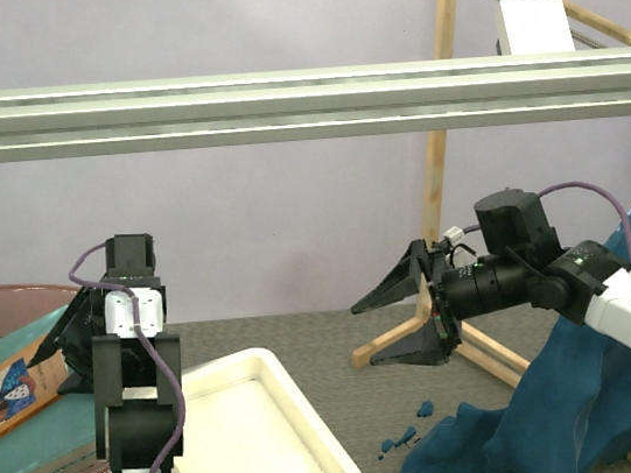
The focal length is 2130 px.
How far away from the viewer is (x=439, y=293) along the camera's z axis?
2.28m

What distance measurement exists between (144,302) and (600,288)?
49.8 centimetres

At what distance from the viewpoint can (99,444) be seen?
217.1cm

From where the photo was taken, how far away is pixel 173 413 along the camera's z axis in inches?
85.78

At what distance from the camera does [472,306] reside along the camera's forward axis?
90.45 inches

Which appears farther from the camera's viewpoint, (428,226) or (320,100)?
(428,226)

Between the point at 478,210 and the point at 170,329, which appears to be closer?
the point at 478,210

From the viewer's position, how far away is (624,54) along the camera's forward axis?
5.344ft

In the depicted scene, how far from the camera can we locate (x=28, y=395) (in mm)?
2666

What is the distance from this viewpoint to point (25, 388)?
2.68 m

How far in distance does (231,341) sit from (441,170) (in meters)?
0.39

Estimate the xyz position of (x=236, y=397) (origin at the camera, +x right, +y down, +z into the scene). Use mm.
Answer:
(-92, 187, 2460)

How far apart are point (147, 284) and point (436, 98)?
0.87 meters

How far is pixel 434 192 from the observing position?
9.339 feet

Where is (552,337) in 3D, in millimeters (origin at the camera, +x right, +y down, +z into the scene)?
(270, 115, 2420)

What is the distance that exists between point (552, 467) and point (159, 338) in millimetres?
539

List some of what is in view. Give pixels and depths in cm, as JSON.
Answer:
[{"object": "wooden clothes rack", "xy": [448, 22], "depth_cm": 270.1}, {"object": "white box", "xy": [321, 439], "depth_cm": 234.8}]

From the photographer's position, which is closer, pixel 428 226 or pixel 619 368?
pixel 619 368
